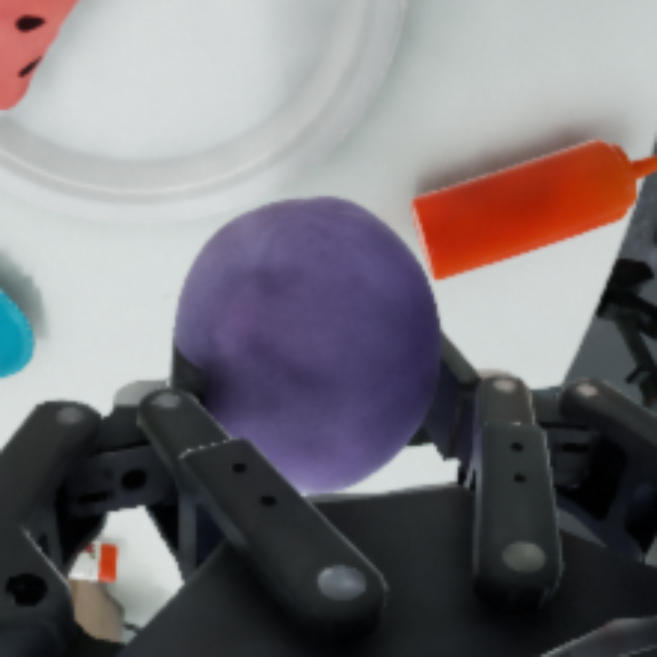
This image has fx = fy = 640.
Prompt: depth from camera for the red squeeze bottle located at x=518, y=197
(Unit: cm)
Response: I'd say 23.9cm.

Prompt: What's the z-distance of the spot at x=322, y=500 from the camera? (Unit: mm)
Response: Its depth is about 103mm.

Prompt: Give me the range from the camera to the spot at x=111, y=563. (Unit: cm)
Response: It's roughly 48.3cm from the lens.

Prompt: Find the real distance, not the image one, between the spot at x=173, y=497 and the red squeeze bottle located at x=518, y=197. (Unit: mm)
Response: The distance is about 176mm.

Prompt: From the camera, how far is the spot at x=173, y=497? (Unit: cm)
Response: The depth is 12.4cm.

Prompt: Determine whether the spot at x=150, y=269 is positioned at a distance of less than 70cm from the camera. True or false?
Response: True.

